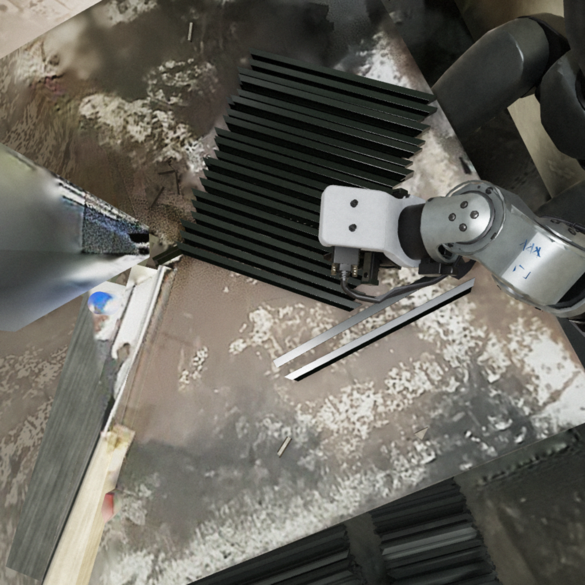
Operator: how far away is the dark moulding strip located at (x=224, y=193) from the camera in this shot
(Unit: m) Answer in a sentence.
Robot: The estimated depth of the dark moulding strip located at (x=224, y=193) from the camera is 0.550 meters.
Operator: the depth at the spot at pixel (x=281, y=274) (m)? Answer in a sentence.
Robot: The estimated depth of the spot at pixel (x=281, y=274) from the camera is 0.540 meters.
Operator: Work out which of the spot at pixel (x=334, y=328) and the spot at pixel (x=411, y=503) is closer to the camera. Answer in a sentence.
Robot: Out of the spot at pixel (x=334, y=328) and the spot at pixel (x=411, y=503), closest to the camera is the spot at pixel (x=334, y=328).
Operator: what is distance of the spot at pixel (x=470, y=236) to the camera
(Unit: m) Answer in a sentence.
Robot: In camera coordinates, the spot at pixel (x=470, y=236) has a depth of 0.332 meters.
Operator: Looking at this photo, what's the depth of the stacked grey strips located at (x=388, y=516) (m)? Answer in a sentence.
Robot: In this image, the depth of the stacked grey strips located at (x=388, y=516) is roughly 1.175 meters.
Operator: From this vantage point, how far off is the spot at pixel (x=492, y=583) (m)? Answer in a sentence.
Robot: The spot at pixel (x=492, y=583) has a depth from the camera of 1.049 meters.
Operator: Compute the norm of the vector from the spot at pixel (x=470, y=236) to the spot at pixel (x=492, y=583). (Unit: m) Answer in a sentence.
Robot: The distance from the spot at pixel (x=470, y=236) to the spot at pixel (x=492, y=583) is 1.064 meters.
